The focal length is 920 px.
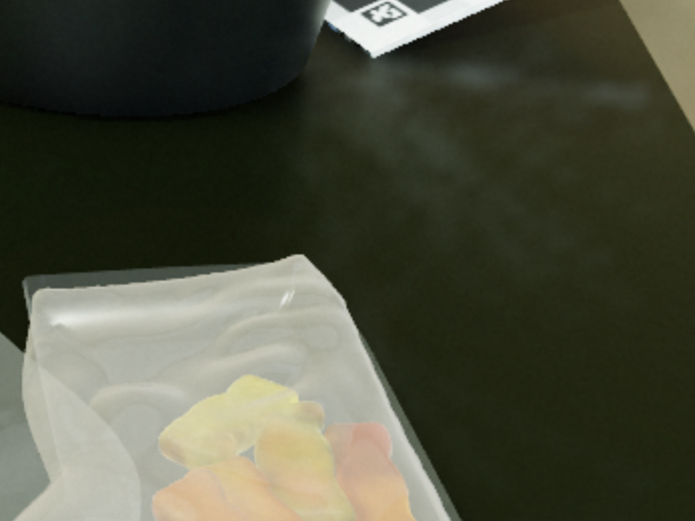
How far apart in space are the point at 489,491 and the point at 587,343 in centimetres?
6.5

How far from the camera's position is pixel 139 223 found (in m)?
0.243

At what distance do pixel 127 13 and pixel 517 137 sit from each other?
14.7 centimetres

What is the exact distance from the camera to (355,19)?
1.267ft

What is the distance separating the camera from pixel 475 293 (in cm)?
25.1

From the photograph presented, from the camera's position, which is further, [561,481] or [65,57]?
[65,57]

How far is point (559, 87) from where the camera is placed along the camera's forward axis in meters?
0.384

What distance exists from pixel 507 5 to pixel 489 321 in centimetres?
26.1

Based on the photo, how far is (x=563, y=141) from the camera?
34.2cm

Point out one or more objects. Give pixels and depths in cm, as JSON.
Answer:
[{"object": "clear candy packaging", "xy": [191, 465], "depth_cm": 14.8}]

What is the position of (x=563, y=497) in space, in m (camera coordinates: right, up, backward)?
(0.043, -0.049, -0.197)

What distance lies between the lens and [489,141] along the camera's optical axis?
330 millimetres

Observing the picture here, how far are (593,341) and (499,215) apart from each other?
0.058 meters

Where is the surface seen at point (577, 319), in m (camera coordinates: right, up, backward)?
(0.059, -0.015, -0.251)

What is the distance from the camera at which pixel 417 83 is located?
0.360 meters

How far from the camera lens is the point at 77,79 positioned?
273 mm
